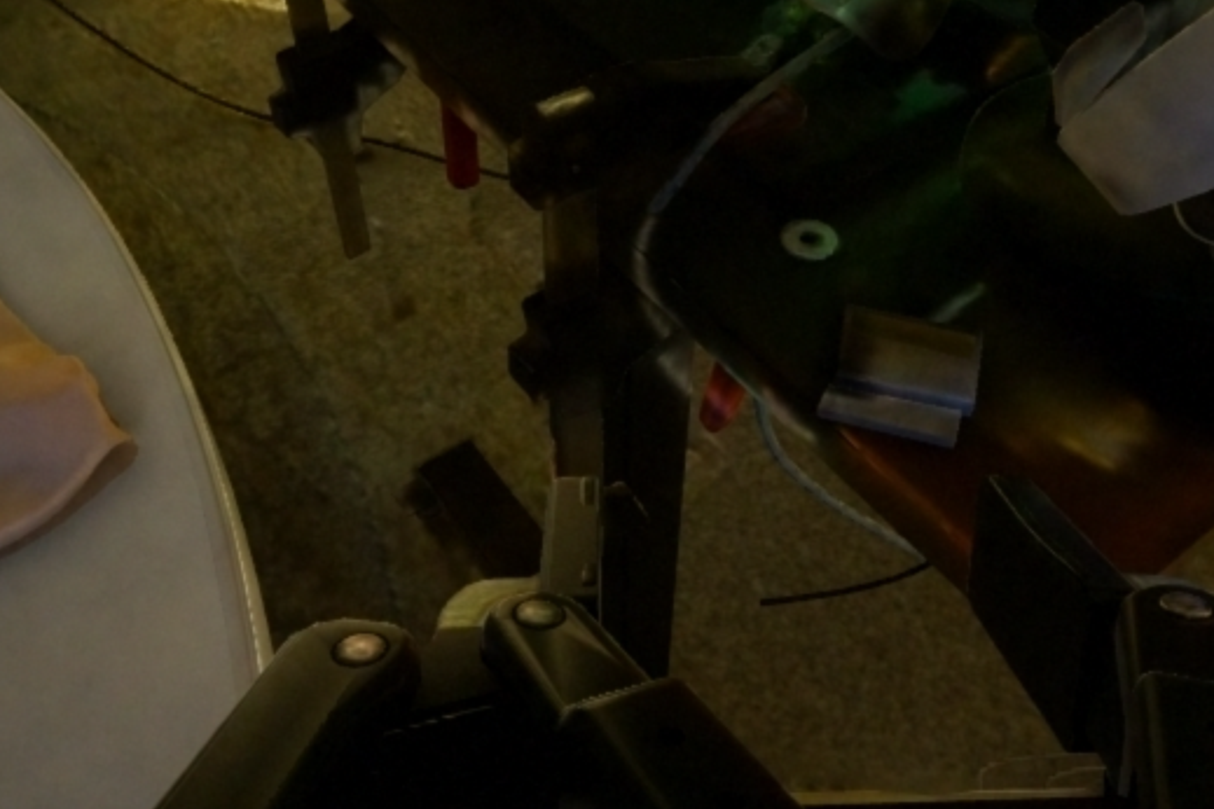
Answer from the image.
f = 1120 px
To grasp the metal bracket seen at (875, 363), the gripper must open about 4.0 cm.
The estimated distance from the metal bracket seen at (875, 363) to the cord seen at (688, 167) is 9.6 cm.
